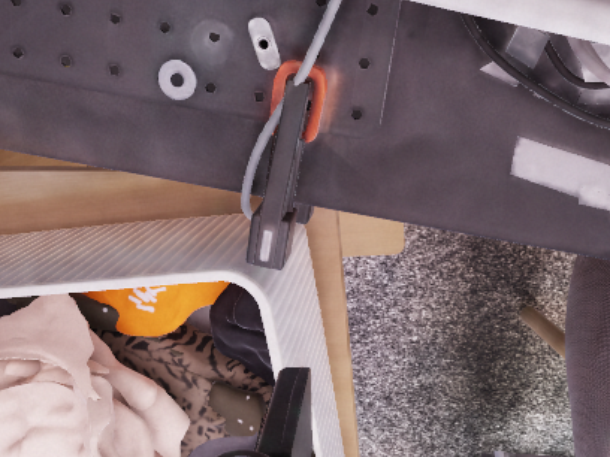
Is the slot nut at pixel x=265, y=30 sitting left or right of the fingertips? Left
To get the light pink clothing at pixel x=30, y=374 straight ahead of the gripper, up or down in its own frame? Down
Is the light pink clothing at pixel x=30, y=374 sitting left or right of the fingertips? Left
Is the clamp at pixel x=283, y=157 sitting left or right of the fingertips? Left
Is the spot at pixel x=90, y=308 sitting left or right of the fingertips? Left
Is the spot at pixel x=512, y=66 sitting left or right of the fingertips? Right
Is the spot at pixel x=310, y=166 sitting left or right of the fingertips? Left
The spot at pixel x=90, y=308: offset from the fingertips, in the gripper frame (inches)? 9.7 inches to the left, 4.4 inches down and 13.7 inches forward
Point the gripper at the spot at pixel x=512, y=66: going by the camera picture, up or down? Up
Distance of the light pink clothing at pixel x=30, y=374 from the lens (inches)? 19.2 inches
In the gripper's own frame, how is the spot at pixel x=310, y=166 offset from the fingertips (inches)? 2.6 inches to the left, 0.6 inches up and 9.2 inches forward
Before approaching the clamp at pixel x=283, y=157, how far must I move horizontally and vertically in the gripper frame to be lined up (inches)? 3.0 inches to the left and 1.0 inches up
